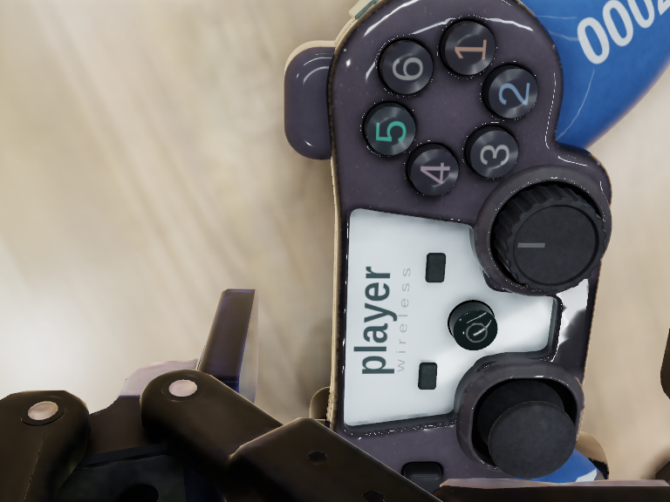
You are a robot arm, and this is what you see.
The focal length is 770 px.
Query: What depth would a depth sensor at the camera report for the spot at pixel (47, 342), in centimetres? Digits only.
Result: 19.9
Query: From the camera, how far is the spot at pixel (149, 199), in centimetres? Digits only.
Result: 18.9
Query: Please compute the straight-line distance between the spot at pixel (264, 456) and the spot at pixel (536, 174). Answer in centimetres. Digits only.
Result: 8.7
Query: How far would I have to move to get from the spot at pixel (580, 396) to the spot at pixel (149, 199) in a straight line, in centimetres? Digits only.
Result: 11.1
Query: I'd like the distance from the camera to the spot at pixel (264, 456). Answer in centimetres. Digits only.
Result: 8.9
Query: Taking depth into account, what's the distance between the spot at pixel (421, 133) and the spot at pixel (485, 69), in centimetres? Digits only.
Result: 1.7
